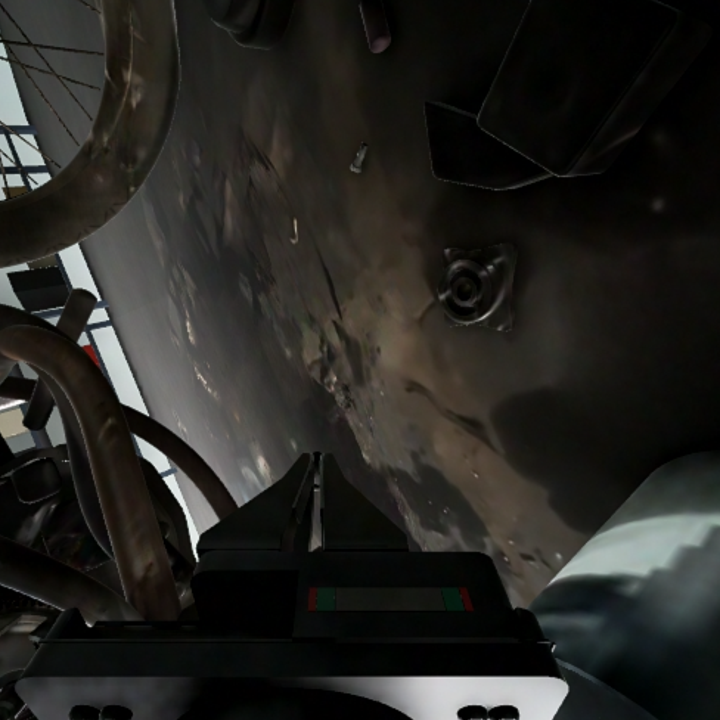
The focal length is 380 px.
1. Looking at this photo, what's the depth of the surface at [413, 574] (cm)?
7.9
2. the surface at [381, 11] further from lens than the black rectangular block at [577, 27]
Yes
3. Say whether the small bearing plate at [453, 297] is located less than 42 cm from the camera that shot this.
Yes
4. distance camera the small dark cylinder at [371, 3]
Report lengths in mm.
267
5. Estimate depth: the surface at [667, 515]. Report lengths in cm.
15.2
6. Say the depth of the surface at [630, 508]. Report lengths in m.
0.173
